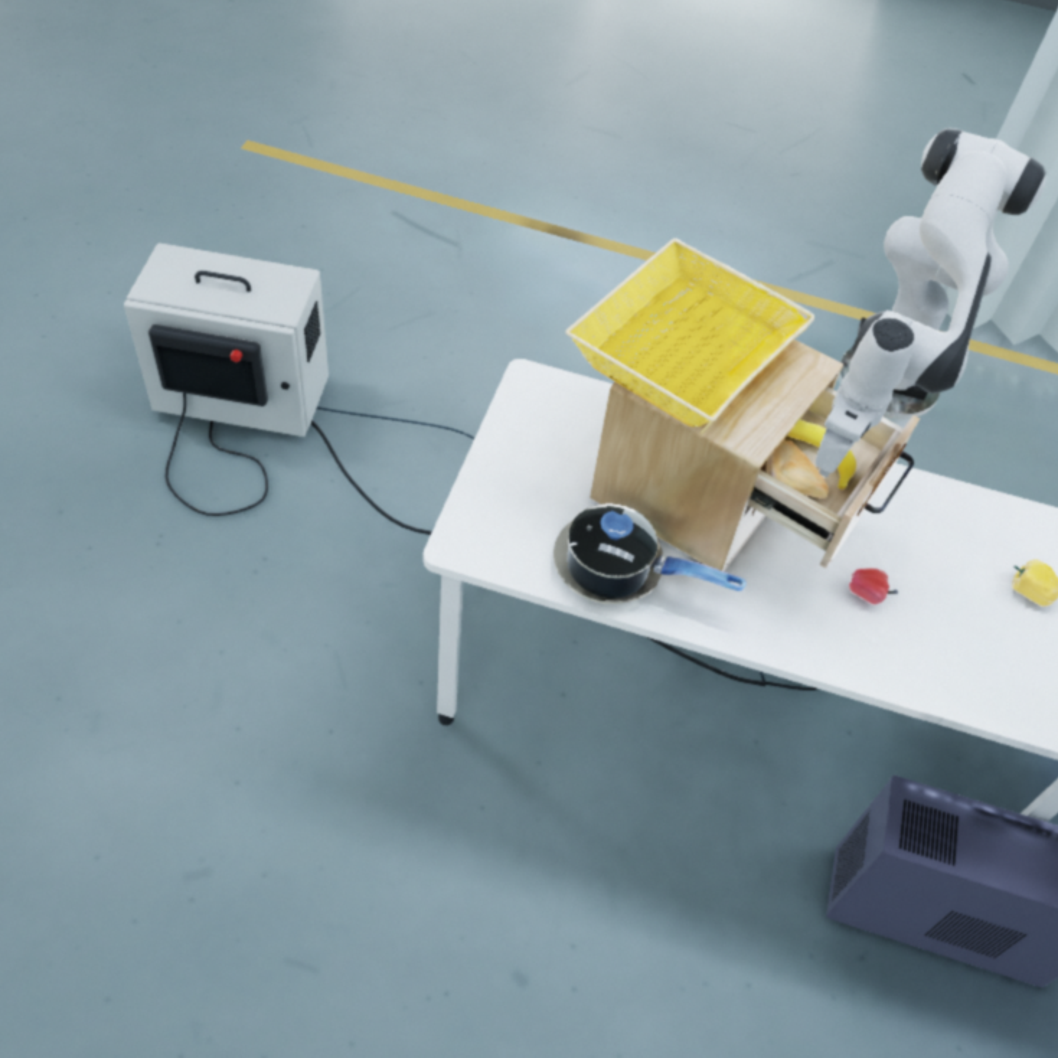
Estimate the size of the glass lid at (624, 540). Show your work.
Real size ~ 17.1 cm
Edge pixels: (568, 540), (657, 540)
Apparent size = 657 - 568 = 89 px
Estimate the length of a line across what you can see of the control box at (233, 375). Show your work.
Real size ~ 51.7 cm
Edge pixels: (145, 383), (328, 367)
Apparent size = sqrt((328 - 145)**2 + (383 - 367)**2) = 184 px
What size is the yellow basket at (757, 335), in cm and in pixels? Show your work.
Real size ~ 31.4 cm
Edge pixels: (633, 272), (747, 384)
Apparent size = sqrt((747 - 633)**2 + (384 - 272)**2) = 160 px
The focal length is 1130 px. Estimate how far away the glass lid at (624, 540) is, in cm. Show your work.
Distance from the camera = focal length * real size / apparent size = 1130 * 17.1 / 89 = 217.1 cm
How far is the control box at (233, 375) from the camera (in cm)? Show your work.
Distance from the camera = focal length * real size / apparent size = 1130 * 51.7 / 184 = 317.5 cm
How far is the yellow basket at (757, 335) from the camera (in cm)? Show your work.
Distance from the camera = focal length * real size / apparent size = 1130 * 31.4 / 160 = 221.8 cm
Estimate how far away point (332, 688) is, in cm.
284.8
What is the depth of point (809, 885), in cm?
265.0
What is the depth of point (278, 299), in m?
3.045
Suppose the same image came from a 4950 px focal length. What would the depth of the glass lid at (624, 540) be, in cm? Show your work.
Distance from the camera = focal length * real size / apparent size = 4950 * 17.1 / 89 = 951.1 cm
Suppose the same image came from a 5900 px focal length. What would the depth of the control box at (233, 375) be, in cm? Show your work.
Distance from the camera = focal length * real size / apparent size = 5900 * 51.7 / 184 = 1657.8 cm
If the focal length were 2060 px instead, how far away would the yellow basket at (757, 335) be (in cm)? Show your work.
Distance from the camera = focal length * real size / apparent size = 2060 * 31.4 / 160 = 404.3 cm
